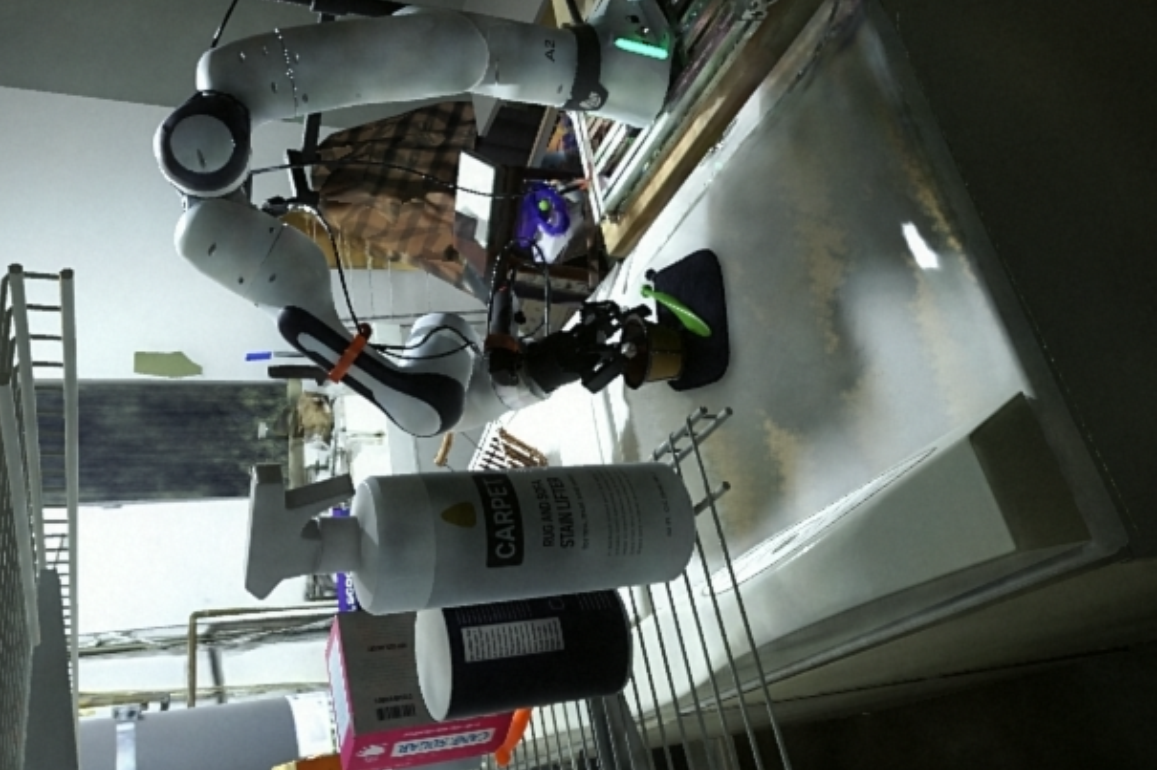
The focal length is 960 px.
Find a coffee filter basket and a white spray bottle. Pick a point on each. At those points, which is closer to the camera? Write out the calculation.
Coffee filter basket: pixel (653, 362), depth ≈ 117.5 cm
White spray bottle: pixel (542, 535), depth ≈ 56.4 cm
Comparison: 56.4 < 117.5
Answer: white spray bottle
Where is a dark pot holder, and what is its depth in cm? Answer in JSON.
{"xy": [706, 362], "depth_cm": 116.6}
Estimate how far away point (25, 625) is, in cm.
60.1
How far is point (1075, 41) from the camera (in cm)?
110.4
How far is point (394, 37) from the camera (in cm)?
120.7
